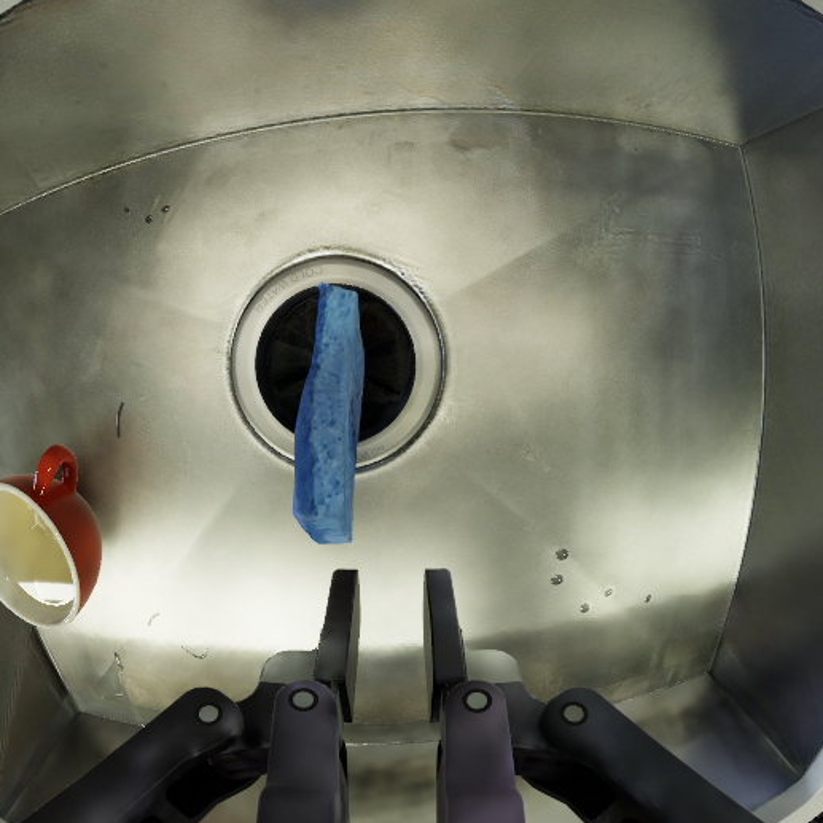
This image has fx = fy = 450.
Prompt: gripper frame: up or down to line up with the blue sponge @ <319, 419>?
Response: up

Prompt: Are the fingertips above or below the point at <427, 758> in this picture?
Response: above

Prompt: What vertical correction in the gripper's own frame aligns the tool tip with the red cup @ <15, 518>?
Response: down: 37mm

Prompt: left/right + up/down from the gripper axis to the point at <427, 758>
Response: right: 24mm, then down: 237mm

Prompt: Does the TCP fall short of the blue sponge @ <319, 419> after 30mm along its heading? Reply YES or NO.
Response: YES

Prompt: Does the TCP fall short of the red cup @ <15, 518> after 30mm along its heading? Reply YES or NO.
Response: YES

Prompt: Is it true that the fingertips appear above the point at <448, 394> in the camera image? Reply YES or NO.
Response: NO

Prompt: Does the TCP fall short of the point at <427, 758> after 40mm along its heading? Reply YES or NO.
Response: YES

